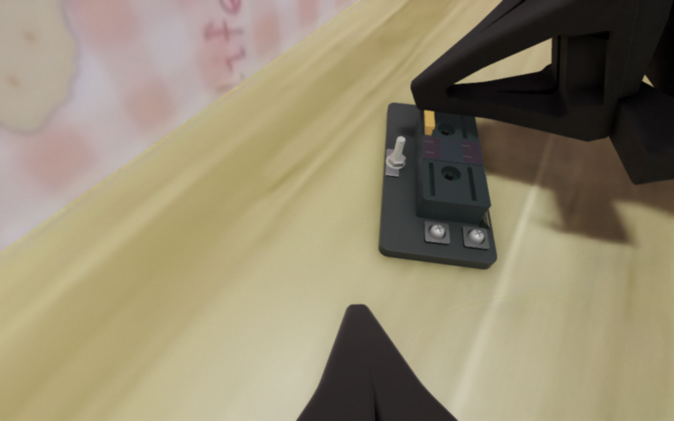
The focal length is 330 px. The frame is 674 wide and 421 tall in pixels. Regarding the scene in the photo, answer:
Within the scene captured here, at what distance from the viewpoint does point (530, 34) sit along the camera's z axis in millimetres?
117

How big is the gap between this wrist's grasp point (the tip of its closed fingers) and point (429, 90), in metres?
0.11

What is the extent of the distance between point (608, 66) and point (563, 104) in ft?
0.08

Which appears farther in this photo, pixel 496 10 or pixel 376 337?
pixel 496 10

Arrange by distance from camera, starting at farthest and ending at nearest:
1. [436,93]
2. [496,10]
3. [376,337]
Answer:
[436,93], [496,10], [376,337]

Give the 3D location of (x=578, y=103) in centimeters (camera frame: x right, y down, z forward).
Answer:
(9.5, -4.2, 13.1)

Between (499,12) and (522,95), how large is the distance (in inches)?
1.48

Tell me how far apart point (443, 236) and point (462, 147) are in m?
0.04

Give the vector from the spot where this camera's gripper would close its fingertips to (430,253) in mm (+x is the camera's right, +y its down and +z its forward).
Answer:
(33, -11, 53)

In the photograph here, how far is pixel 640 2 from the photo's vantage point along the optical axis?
99 millimetres

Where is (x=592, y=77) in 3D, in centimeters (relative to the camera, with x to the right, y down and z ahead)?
(9.7, -5.0, 12.6)

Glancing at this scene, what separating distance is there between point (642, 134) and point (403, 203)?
8.6 cm

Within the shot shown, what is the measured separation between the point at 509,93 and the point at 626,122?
0.04 meters

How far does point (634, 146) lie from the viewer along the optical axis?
0.12m

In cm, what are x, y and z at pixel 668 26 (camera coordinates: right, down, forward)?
(12.6, -7.0, 12.6)

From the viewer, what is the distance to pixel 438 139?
6.17 inches

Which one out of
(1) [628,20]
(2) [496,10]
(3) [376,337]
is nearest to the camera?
(3) [376,337]

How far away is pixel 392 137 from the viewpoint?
0.18 meters

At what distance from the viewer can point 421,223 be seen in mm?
144

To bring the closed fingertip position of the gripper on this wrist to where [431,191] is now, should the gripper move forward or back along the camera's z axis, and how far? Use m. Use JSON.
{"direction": "forward", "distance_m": 0.060}

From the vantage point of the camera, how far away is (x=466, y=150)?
15.3cm

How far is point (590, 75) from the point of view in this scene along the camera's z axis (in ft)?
0.41

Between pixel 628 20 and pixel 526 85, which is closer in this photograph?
pixel 628 20

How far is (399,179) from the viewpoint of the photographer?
0.520 ft

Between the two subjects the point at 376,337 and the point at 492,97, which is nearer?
the point at 376,337

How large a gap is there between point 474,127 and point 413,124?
33 mm
